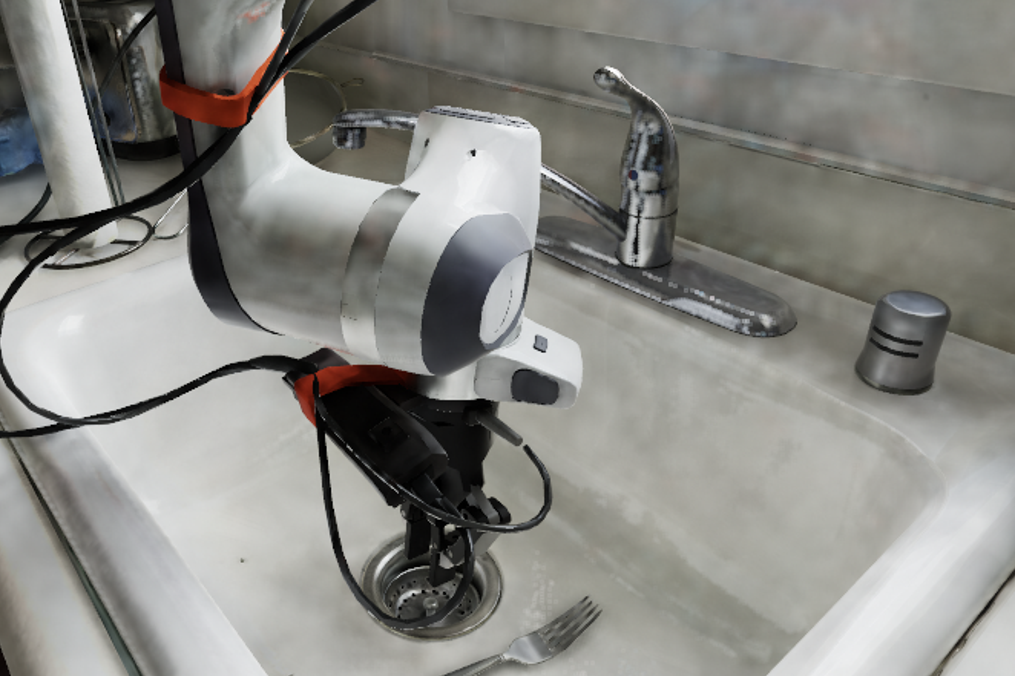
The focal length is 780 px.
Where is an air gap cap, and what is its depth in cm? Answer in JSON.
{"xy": [929, 327], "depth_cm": 47.5}
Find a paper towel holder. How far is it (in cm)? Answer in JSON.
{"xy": [34, 60], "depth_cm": 68.9}
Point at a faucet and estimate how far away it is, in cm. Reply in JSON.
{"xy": [679, 276], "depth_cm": 61.8}
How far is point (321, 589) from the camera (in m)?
0.64
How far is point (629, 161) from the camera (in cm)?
59.1
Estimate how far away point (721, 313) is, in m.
0.58
